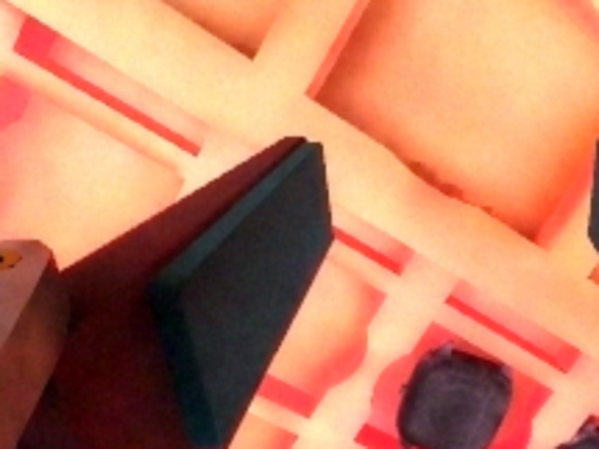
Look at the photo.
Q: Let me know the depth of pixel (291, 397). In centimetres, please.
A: About 22.0 centimeters.
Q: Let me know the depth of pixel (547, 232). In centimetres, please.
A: Roughly 15.3 centimeters.
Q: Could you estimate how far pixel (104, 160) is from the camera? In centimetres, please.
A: Its depth is about 22.3 centimeters.
